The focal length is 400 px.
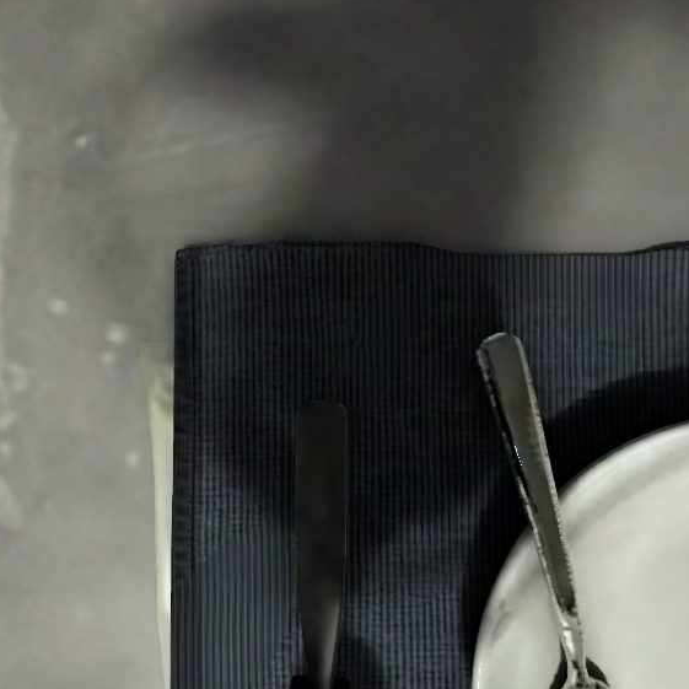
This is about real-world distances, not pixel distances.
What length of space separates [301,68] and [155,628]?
24.6 centimetres

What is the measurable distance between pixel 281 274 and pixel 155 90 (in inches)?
3.91

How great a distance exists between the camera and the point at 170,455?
0.162 meters

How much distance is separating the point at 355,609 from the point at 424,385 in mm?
96

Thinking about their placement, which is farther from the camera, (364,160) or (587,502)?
(364,160)

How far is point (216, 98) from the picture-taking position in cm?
17.9

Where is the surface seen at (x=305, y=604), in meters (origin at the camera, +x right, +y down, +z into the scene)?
(-0.012, 0.078, 0.115)

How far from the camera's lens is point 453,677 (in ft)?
0.516

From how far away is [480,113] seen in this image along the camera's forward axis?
18.4 cm

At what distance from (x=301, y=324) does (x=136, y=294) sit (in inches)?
2.83

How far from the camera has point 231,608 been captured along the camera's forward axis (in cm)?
15.5

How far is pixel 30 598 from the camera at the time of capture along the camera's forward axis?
15.3 centimetres

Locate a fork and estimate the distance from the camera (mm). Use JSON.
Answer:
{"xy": [520, 418], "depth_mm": 135}

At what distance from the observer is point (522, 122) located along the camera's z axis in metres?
0.185

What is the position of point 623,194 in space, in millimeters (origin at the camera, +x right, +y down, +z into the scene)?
(118, -63, 184)

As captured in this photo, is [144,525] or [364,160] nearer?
[144,525]

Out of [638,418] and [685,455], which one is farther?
[638,418]

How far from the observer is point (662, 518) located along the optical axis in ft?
0.515
